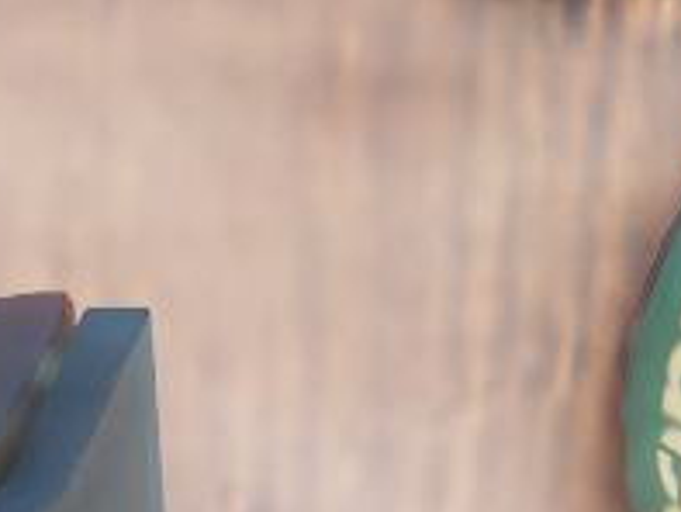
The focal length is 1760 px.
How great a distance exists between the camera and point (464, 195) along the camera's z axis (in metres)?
0.142

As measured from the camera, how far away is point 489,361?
0.147 metres

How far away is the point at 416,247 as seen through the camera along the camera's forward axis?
0.141m

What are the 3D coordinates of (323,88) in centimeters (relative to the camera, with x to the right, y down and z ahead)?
(-0.1, -1.3, 13.4)

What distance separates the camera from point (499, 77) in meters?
0.140

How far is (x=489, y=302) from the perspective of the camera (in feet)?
0.477

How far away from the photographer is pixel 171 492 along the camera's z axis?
0.138 metres

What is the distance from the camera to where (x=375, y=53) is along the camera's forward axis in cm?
13.5

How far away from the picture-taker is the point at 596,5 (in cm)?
14.2

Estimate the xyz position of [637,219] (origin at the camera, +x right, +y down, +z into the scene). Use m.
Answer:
(0.025, -0.003, 0.149)

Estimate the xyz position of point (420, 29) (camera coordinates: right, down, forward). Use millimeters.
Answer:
(6, -18, 136)

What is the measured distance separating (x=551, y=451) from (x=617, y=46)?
0.116 feet

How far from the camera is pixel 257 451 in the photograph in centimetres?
14.0

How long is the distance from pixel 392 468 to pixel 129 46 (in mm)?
42
